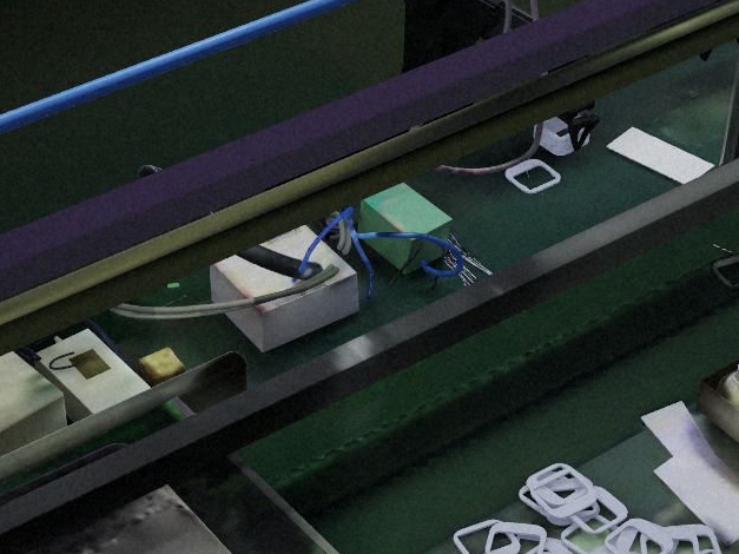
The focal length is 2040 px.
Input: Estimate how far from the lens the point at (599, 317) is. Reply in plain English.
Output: The distance from the camera to the point at (599, 317) is 3.57 metres.
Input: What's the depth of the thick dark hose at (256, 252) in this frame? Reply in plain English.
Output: The scene depth at the thick dark hose at (256, 252) is 3.35 metres.
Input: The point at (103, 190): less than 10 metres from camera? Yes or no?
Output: yes
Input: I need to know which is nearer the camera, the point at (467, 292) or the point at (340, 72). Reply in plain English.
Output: Of the point at (467, 292) and the point at (340, 72), the one in front from the camera's view is the point at (467, 292).
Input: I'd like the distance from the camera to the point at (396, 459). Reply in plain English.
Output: The camera sees the point at (396, 459) at a depth of 3.29 metres.
